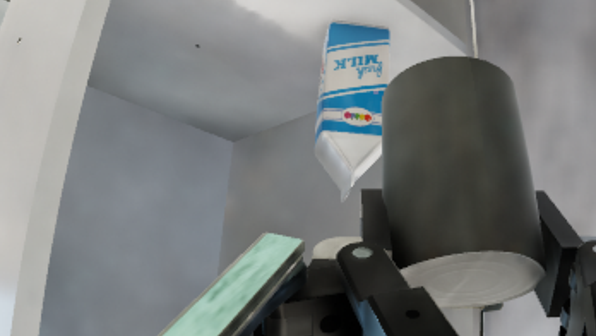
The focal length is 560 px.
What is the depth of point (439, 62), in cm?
15.9
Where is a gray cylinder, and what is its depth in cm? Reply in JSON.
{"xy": [473, 119], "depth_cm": 14.7}
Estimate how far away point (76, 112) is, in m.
0.169
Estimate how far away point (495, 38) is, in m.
0.358
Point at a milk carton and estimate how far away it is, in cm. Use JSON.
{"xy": [346, 79], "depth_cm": 32.8}
